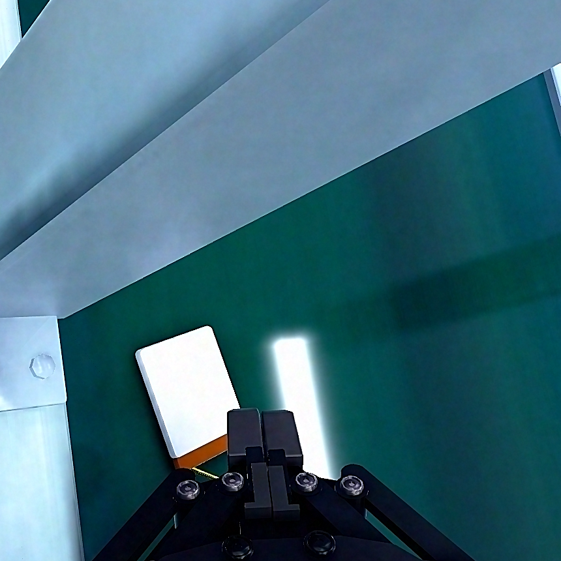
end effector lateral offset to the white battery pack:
21 millimetres left.
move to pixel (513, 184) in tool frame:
172 millimetres right; 17 millimetres down; 239 millimetres forward.
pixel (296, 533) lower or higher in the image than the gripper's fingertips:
Lower.
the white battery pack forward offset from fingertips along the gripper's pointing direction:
40 millimetres.
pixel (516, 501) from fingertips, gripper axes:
136 millimetres right; 127 millimetres down; 93 millimetres forward.
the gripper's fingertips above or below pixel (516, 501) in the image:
Above.
